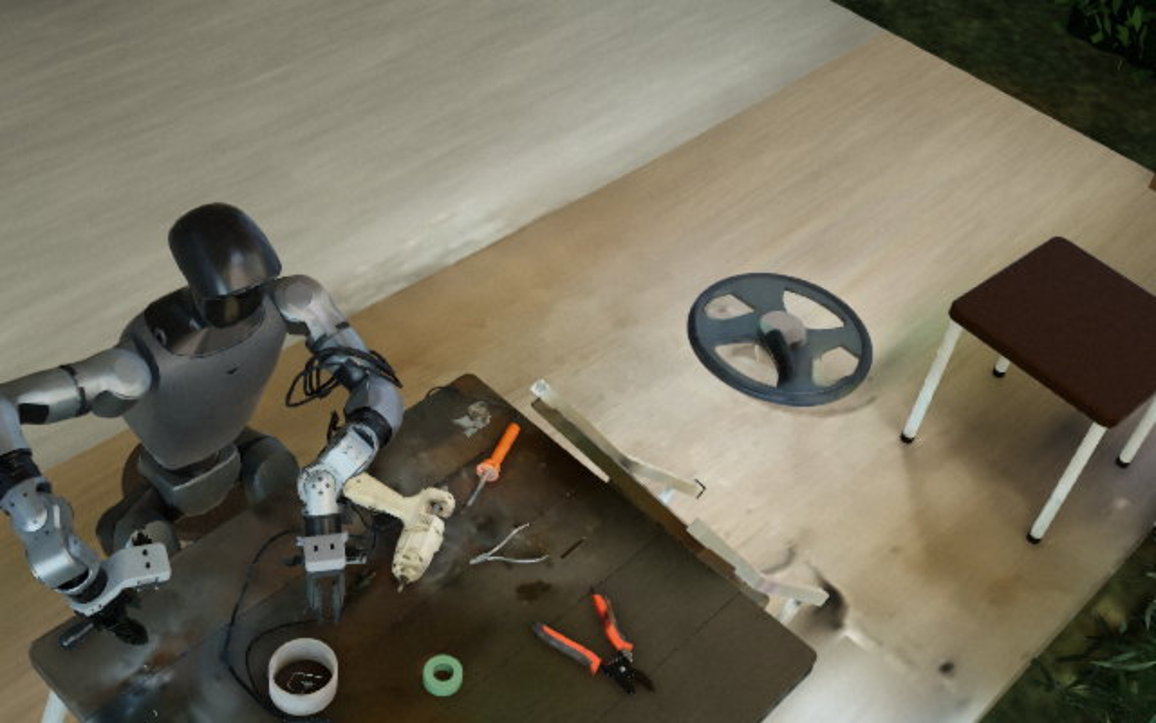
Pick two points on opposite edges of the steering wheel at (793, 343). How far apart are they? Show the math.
True span ≈ 47.9 cm
Edge pixels: (690, 309), (870, 369)
Apparent span = √((870 − 690)² + (369 − 309)²) = 190 px
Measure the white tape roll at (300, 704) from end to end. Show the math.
True span ≈ 9.8 cm
Edge pixels: (303, 638), (303, 715)
Apparent span = 715 − 638 = 77 px
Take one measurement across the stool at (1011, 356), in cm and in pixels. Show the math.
True span ≈ 42.1 cm
Edge pixels: (950, 308), (1105, 429)
Apparent span = √((1105 − 950)² + (429 − 308)²) = 197 px
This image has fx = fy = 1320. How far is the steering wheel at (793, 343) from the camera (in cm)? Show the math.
Distance = focal length × true span ÷ apparent span = 1320 × 47.9 ÷ 190 = 332.8 cm
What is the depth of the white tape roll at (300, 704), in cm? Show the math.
Distance = focal length × true span ÷ apparent span = 1320 × 9.8 ÷ 77 = 168.0 cm
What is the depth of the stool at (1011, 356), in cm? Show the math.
Distance = focal length × true span ÷ apparent span = 1320 × 42.1 ÷ 197 = 282.1 cm
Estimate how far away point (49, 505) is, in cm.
149.1
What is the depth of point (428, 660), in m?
1.756
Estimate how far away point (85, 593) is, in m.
1.514
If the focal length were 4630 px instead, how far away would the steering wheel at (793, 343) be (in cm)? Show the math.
Distance = focal length × true span ÷ apparent span = 4630 × 47.9 ÷ 190 = 1167.2 cm
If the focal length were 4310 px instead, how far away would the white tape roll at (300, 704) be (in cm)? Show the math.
Distance = focal length × true span ÷ apparent span = 4310 × 9.8 ÷ 77 = 548.5 cm
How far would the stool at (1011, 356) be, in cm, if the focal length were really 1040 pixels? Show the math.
Distance = focal length × true span ÷ apparent span = 1040 × 42.1 ÷ 197 = 222.3 cm
